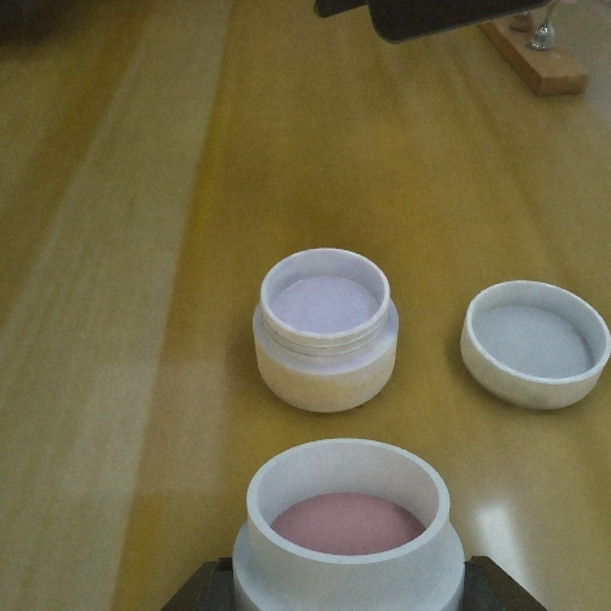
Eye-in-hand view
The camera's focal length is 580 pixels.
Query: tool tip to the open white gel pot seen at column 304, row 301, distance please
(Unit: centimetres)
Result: 6.6 centimetres
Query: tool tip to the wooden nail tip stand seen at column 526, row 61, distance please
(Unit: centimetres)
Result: 23.5 centimetres
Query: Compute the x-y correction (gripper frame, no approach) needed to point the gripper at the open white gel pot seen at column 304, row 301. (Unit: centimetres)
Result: 0.9 centimetres to the left, 2.6 centimetres up
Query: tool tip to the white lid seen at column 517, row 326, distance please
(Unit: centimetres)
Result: 8.4 centimetres
